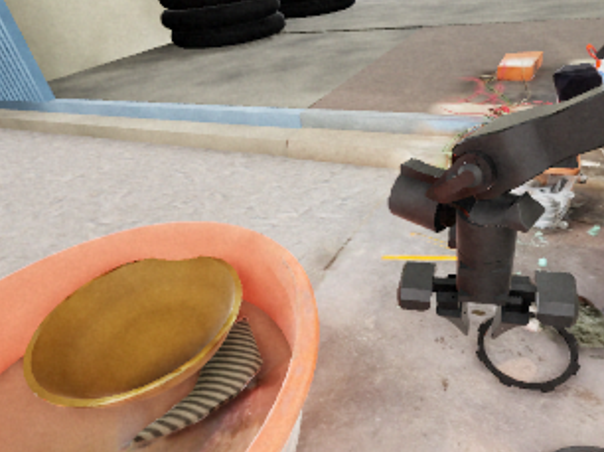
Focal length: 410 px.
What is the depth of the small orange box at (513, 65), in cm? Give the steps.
Actual span ~ 11.3 cm
Endpoints: (497, 67), (540, 64)
Span in pixels = sqrt((540 - 497)**2 + (67 - 64)**2) = 43 px
Depth = focal length * actual span / span in pixels = 410 * 11.3 / 43 = 107.7 cm
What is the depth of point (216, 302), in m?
0.557
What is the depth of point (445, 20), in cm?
193.5
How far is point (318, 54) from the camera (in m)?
1.687
